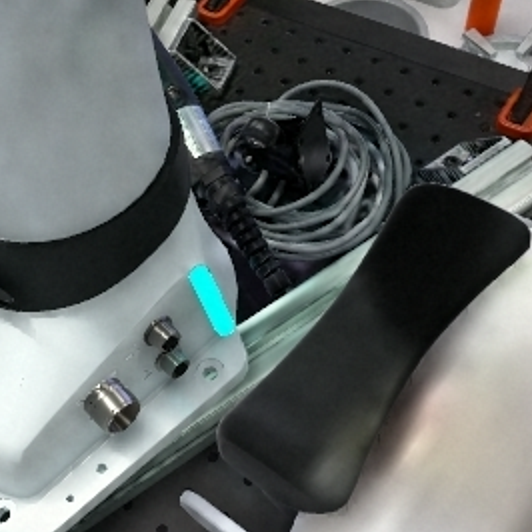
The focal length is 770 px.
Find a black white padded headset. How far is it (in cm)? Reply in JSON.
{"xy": [377, 409], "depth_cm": 28.5}
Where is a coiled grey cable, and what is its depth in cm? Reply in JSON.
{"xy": [343, 133], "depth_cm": 53.8}
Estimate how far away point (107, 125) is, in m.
0.288
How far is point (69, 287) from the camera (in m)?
0.340
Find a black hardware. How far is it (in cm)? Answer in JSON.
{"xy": [273, 139], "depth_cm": 53.5}
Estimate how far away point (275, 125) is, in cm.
53.8
